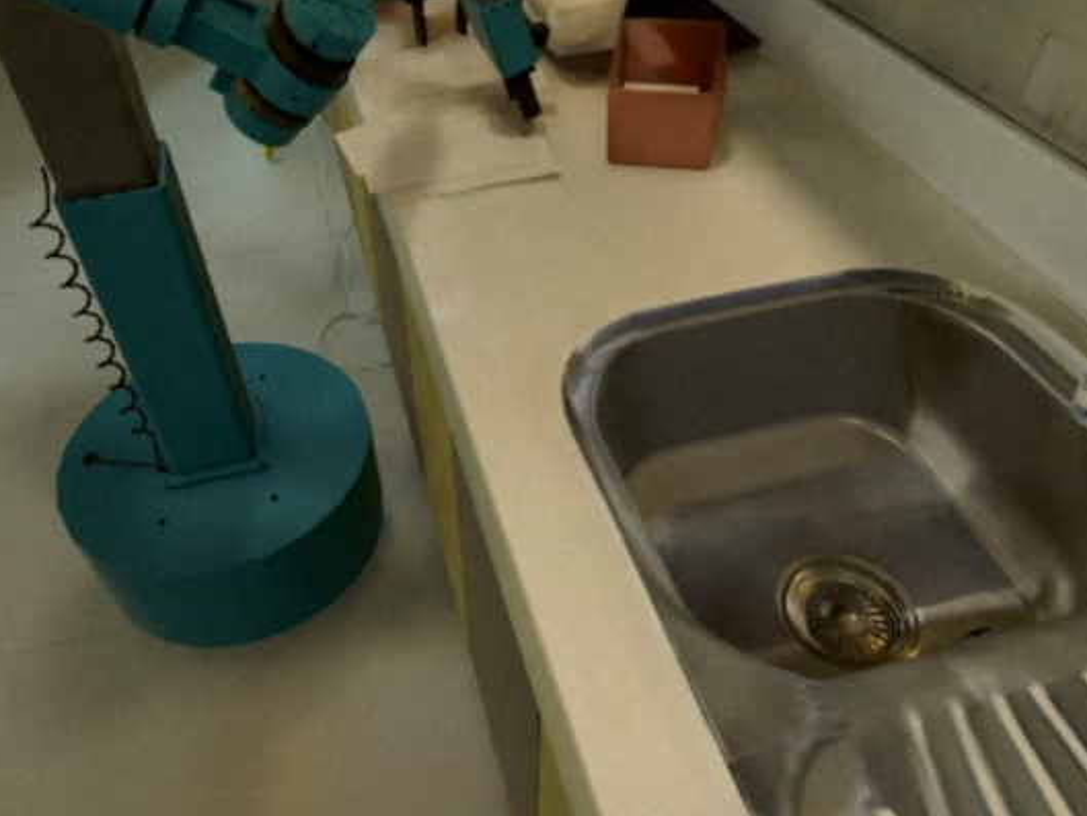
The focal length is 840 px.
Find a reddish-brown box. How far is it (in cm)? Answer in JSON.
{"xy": [679, 48], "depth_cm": 108.9}
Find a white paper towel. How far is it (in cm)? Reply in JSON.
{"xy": [391, 114], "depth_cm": 110.9}
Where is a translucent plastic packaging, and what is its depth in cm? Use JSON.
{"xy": [582, 29], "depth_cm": 118.9}
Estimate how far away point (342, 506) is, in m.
1.43
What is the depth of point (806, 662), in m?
0.73
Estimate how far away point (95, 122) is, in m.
1.03
